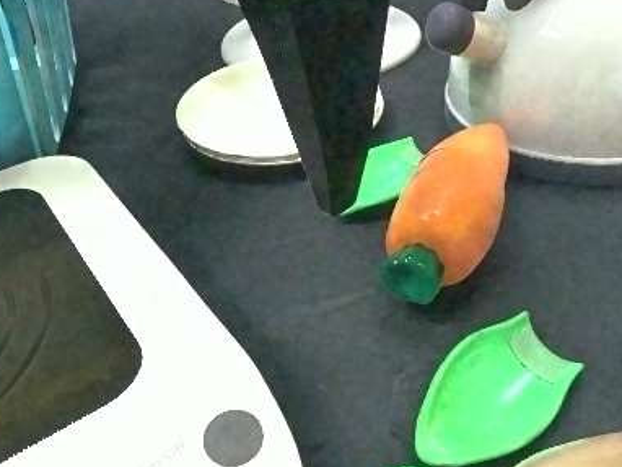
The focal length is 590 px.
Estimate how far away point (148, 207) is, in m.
0.25
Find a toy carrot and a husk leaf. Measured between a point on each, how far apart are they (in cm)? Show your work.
Toy carrot: at (468, 200), depth: about 19.2 cm
Husk leaf: at (510, 368), depth: about 18.0 cm
Difference in the image plane: about 5.4 cm
Depth difference = 19.2 - 18.0 = 1.2 cm
Distance = sqrt(difference in the image plane^2 + depth difference^2) = sqrt(5.4^2 + 1.2^2) = 5.5 cm
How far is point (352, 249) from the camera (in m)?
0.23
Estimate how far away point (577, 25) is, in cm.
22.3
